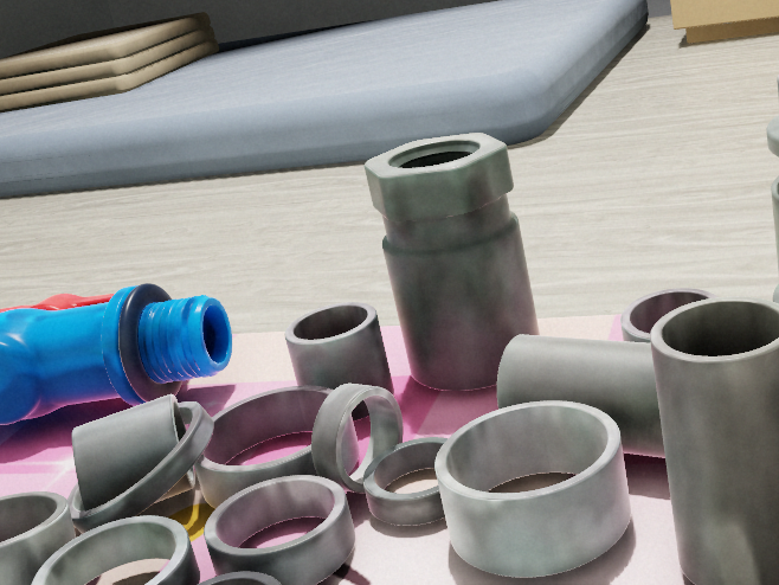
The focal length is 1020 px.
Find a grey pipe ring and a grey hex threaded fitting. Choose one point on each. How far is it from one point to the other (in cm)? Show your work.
Grey pipe ring: at (555, 515), depth ≈ 16.7 cm
Grey hex threaded fitting: at (468, 329), depth ≈ 23.4 cm
Difference across the image ≈ 2.9 cm
Depth difference = 23.4 − 16.7 = 6.7 cm
Total distance = √(difference across the image² + depth difference²) = √(2.9² + 6.7²) = 7.3 cm
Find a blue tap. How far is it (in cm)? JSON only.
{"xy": [113, 361], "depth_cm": 24.3}
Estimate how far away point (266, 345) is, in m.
0.29
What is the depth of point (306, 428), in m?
0.23
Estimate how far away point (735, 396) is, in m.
0.14
